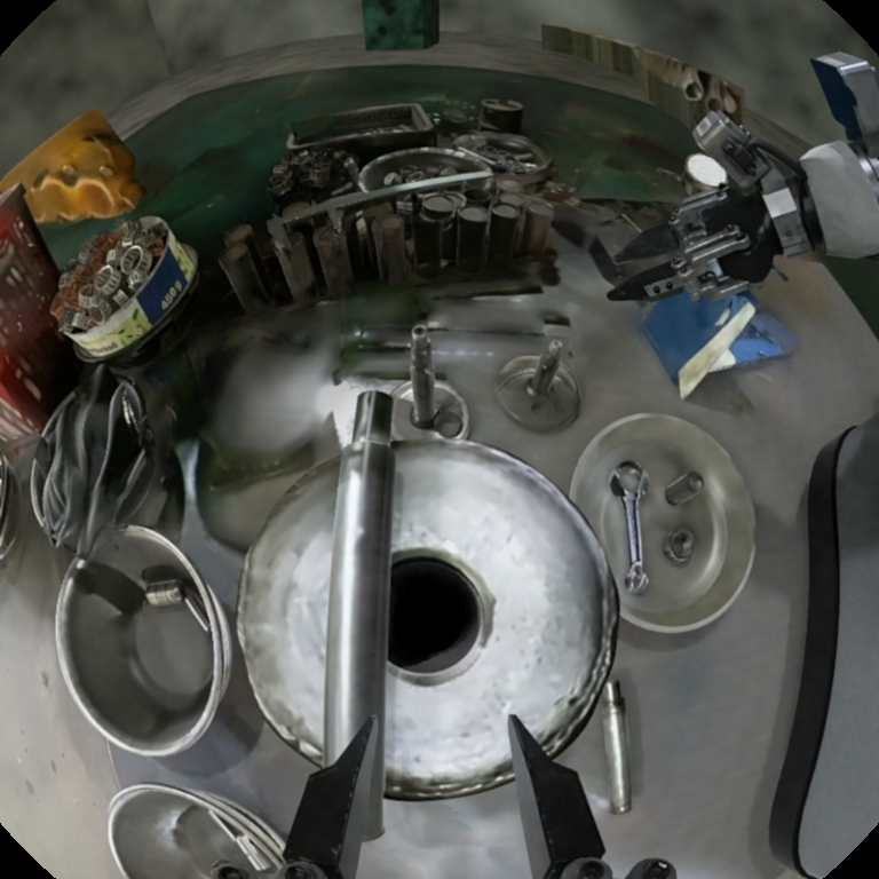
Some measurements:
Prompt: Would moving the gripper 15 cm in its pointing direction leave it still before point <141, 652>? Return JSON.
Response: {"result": true}

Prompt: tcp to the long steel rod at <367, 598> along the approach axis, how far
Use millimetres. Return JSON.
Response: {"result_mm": 34}

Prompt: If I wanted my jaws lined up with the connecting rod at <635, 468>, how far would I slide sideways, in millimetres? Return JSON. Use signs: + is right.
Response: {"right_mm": 207}

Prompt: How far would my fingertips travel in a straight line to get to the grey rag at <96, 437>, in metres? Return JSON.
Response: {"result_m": 0.431}

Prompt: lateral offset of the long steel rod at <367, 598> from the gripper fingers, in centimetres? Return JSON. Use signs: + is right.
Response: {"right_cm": -2.7}

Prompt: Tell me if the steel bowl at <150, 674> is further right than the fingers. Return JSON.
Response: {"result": false}

